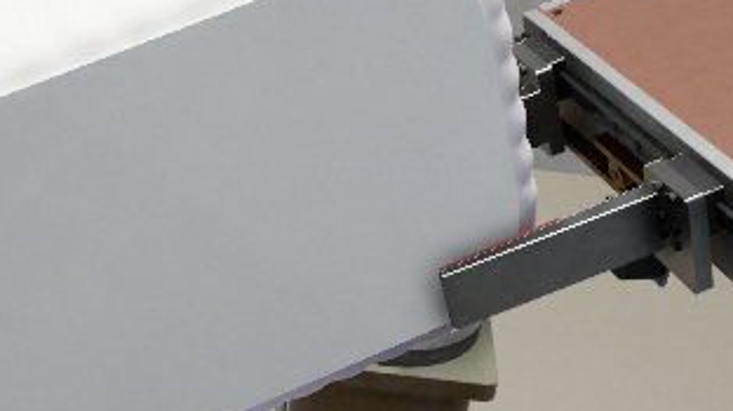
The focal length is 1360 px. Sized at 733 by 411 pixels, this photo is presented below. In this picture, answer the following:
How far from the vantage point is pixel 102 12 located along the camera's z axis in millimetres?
356

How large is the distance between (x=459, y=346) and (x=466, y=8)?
22.08 inches

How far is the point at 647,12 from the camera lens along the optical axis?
1.652ft

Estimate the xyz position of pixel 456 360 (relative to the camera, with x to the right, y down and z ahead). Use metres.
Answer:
(0.061, 0.106, 0.927)

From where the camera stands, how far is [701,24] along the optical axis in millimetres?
488

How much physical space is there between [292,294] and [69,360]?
0.228 feet

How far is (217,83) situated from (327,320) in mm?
92

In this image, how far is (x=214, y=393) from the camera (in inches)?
16.57

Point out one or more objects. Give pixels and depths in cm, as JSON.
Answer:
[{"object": "white storage bin", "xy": [123, 221], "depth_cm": 38.0}]

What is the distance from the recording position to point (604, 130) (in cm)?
49.2

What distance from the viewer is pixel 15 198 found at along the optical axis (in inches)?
14.34

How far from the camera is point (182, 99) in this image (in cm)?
36.8

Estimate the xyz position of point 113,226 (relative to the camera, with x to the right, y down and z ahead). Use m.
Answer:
(-0.071, 0.006, 0.379)

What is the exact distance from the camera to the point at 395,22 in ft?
1.25

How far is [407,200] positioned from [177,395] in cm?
9.3
